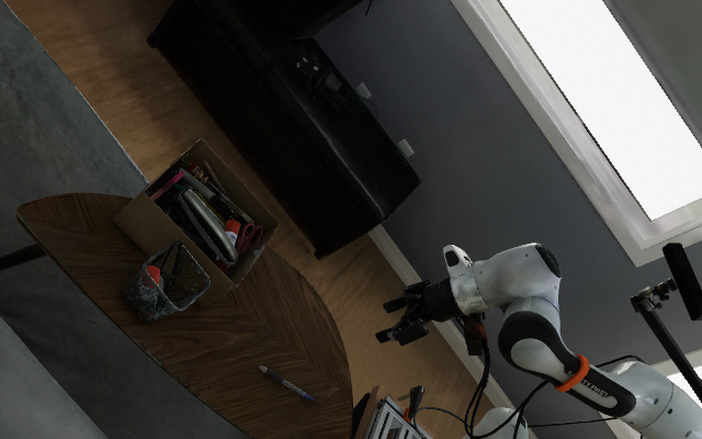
What's the length of the vector from the point at (364, 134) to the pen at (308, 396)? (Unit: m) approximately 1.70m
Give me the depth of the point at (162, 339). (Unit: m) approximately 1.20m
How much larger is the depth of the point at (364, 134) than that of the pen at (308, 396)? (Unit: m) approximately 1.54m
Along the viewing direction, how far away is the point at (589, 238)? (Unit: m) approximately 2.87m
Order the point at (296, 15) and the point at (360, 424) by distance to the camera: which is closest? the point at (360, 424)
Checking: how far is the point at (194, 176) from my camera right now? (Unit: m) approximately 1.38m
Straight-line distance, the point at (360, 424) to the point at (296, 15)? (Unit: m) approximately 1.63m
